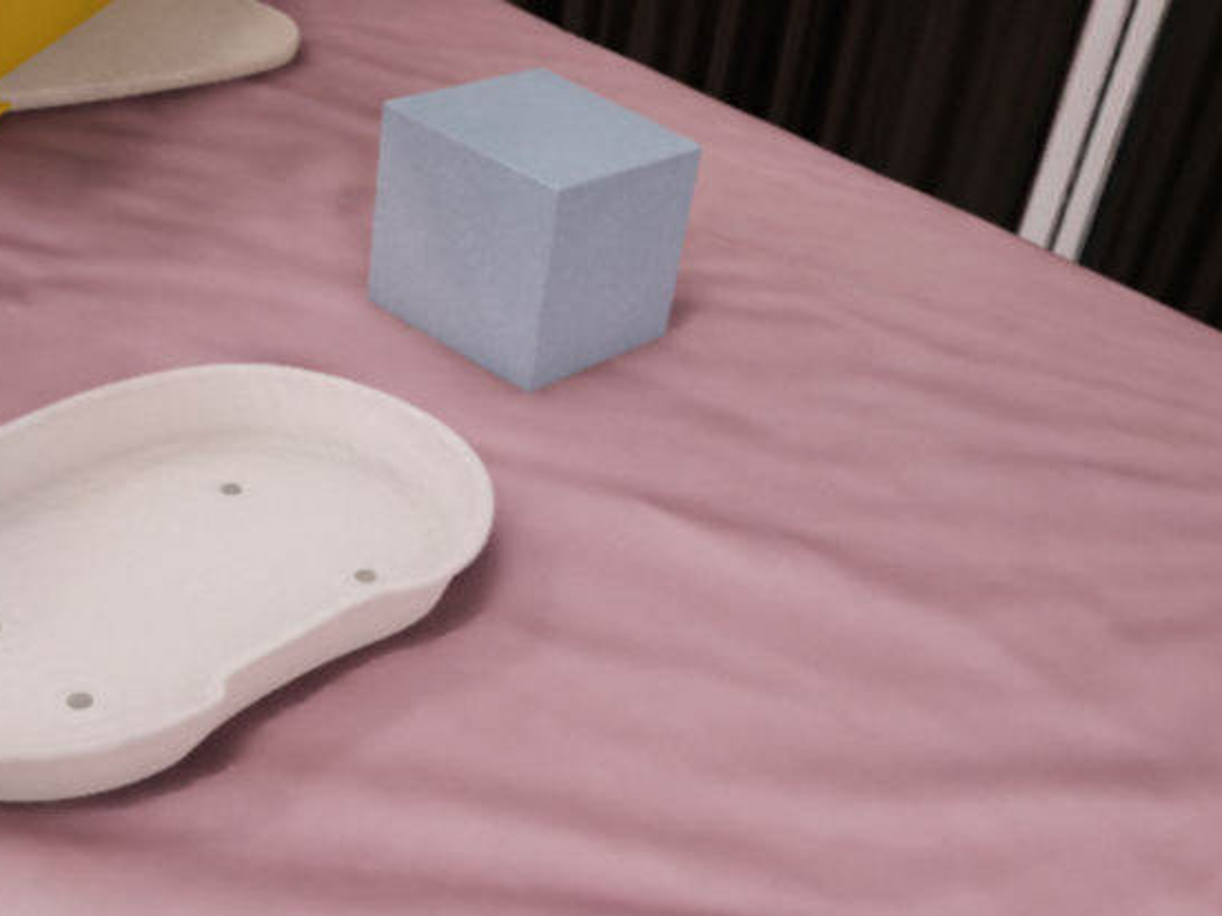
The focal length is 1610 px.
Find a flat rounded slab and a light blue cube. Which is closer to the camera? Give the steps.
Flat rounded slab: pixel (154, 49), depth ≈ 65.5 cm
Light blue cube: pixel (471, 222), depth ≈ 48.3 cm
Comparison: 48.3 < 65.5
Closer to the camera: light blue cube
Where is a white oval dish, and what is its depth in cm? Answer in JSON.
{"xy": [296, 502], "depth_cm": 42.0}
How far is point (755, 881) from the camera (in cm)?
34.4
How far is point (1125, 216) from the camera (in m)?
1.09
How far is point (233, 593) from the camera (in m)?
0.39
